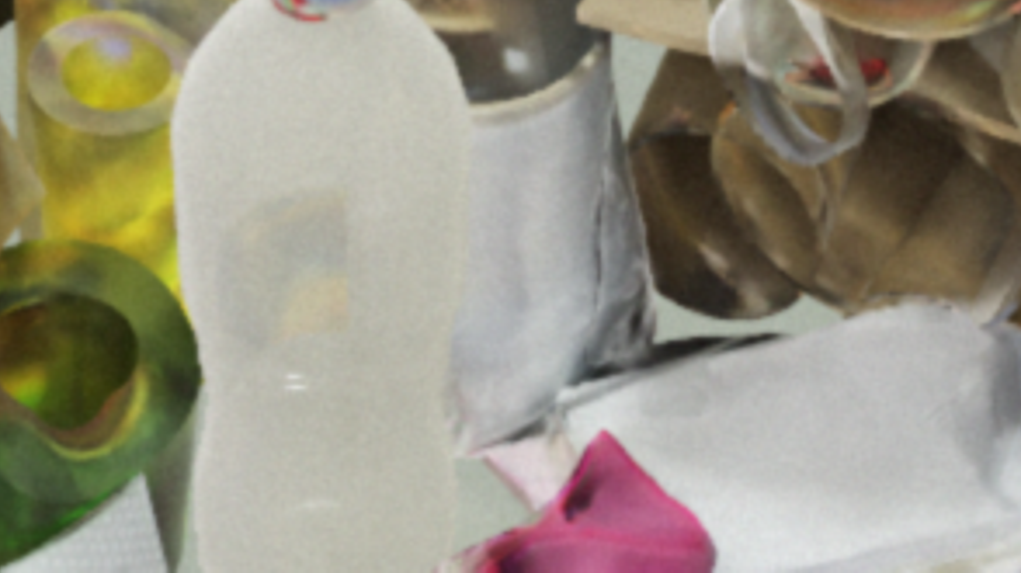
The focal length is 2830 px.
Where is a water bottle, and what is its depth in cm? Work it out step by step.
Position in the image: (345, 123)
Opposite edges: (180, 276), (464, 276)
Size in the image = 464 - 180 = 284 px
Real size: about 7.6 cm
Distance from the camera = focal length * real size / size in the image = 2830 * 7.6 / 284 = 75.7 cm
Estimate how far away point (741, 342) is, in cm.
90.9
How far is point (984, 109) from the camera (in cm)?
76.6
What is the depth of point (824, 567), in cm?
82.4
